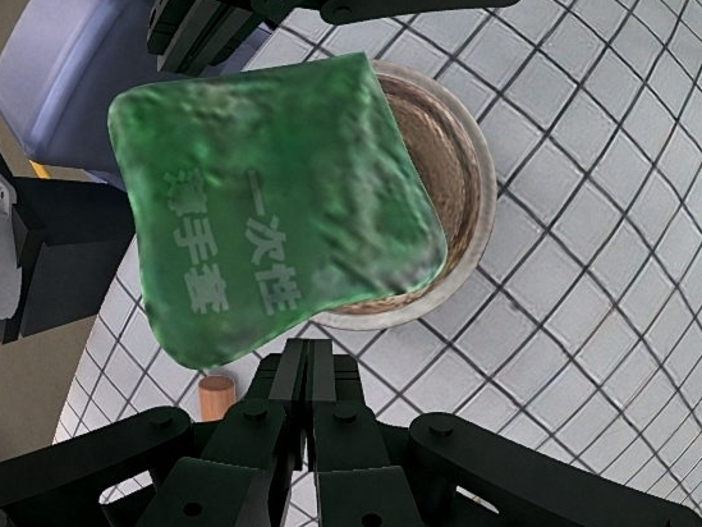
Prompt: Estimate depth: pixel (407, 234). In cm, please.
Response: 11.8 cm

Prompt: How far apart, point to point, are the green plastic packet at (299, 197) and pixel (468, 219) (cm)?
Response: 10.3 cm

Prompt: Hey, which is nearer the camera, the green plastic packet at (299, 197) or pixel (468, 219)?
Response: the green plastic packet at (299, 197)

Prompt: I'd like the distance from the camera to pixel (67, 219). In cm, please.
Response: 32.7 cm

